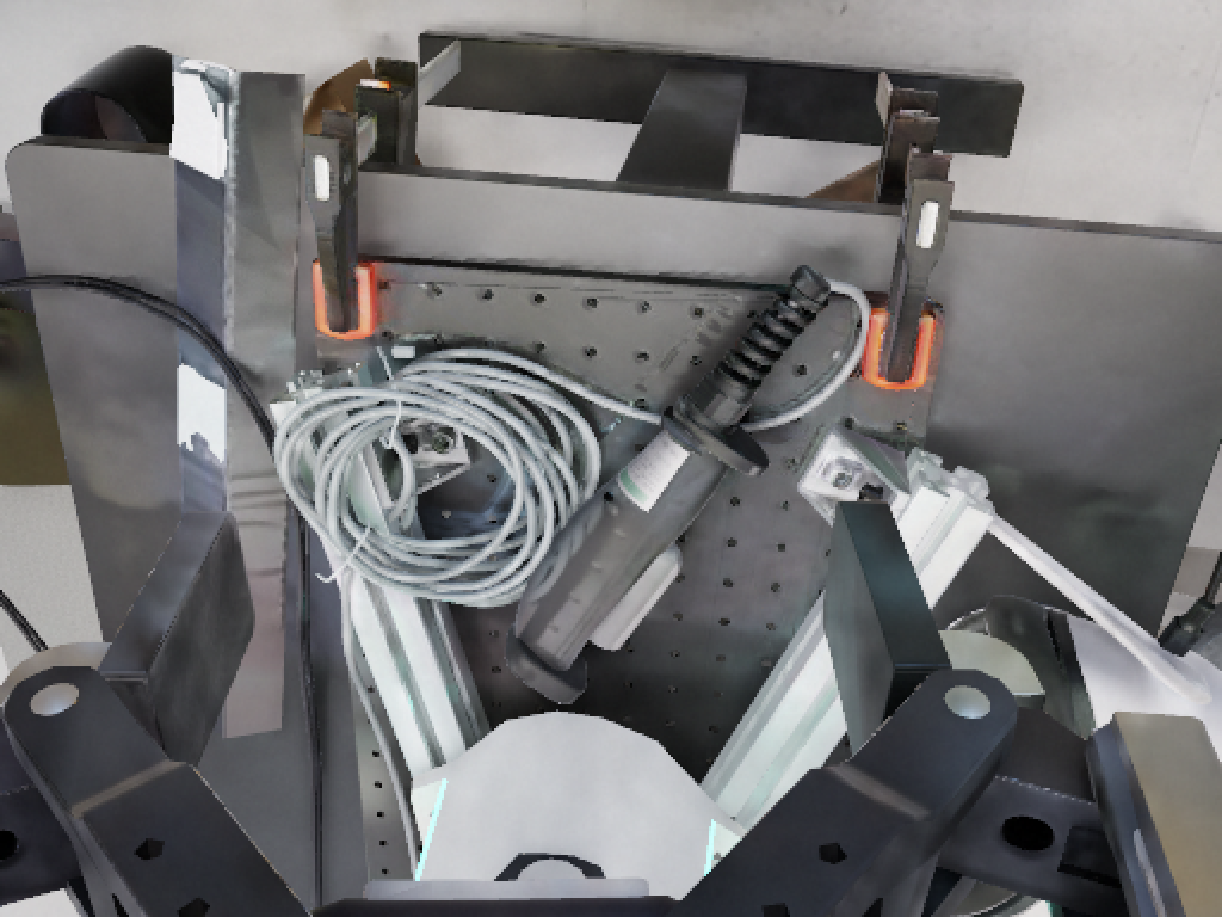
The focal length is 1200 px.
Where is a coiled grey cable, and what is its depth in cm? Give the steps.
Position in the image: (421, 574)
Edge pixels: (413, 596), (452, 363)
Size in the image = sqrt((452 - 413)^2 + (596 - 363)^2) = 236 px
True size ≈ 12.1 cm
Depth = focal length * true size / size in the image = 1200 * 12.1 / 236 = 61.5 cm
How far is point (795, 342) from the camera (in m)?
0.562
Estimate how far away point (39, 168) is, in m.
0.584
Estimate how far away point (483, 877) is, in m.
0.570
